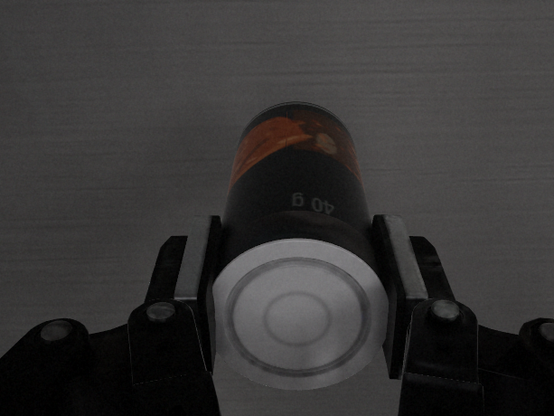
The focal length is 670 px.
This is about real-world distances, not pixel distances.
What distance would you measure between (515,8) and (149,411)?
0.723 feet

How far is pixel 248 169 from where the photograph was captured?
18.0 centimetres

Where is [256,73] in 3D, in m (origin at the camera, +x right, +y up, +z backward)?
(-0.008, 0.054, -0.270)

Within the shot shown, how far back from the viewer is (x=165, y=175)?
11.52 inches

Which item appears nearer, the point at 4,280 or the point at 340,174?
the point at 340,174

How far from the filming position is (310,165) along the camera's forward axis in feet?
0.56

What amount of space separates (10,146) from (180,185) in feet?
0.24

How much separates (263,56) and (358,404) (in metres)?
0.20

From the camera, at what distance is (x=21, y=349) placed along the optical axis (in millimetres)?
118

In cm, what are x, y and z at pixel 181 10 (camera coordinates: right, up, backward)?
(-3.7, 7.6, -25.7)

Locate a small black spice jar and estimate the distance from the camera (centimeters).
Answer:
(292, 172), 16.6 centimeters

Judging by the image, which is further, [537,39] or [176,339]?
[537,39]

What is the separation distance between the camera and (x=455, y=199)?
29.9 cm

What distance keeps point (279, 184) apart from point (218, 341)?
0.131 feet

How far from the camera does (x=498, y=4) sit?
257 millimetres

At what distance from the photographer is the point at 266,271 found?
141mm

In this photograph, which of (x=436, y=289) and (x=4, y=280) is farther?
(x=4, y=280)

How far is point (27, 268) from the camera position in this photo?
0.32m
